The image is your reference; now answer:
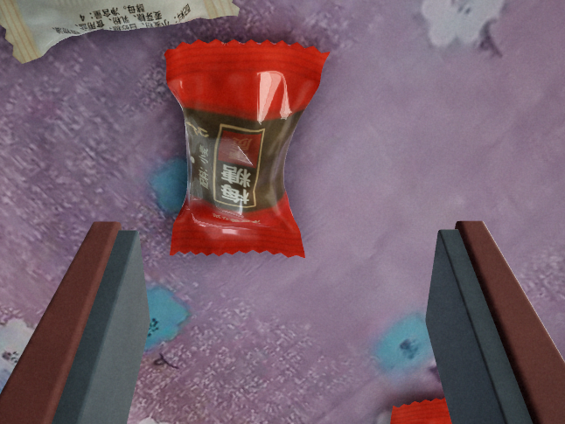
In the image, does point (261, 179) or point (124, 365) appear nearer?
point (124, 365)

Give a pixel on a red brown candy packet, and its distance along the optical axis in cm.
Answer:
[240,134], 16.6 cm

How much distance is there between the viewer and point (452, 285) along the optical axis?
0.101 meters

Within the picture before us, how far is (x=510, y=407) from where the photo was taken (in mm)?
79

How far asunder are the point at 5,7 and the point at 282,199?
3.22 inches

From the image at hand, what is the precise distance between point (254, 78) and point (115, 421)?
9.6 centimetres

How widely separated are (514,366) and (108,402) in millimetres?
51

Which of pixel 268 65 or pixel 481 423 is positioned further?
pixel 268 65

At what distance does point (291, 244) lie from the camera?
195 mm

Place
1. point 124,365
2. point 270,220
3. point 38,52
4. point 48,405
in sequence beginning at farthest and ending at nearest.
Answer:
1. point 270,220
2. point 38,52
3. point 124,365
4. point 48,405

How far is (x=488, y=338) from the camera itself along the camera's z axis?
0.291 feet

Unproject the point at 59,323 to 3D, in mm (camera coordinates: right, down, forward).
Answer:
(-29, 14, 90)

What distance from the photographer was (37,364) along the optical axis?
8.4cm

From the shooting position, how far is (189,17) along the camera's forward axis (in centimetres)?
16.0

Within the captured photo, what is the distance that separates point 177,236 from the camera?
7.64 inches

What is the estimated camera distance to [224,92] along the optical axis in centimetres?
16.7

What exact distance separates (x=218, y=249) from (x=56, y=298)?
0.340 ft

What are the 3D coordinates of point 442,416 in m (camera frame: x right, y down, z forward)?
(0.054, 0.069, 0.238)
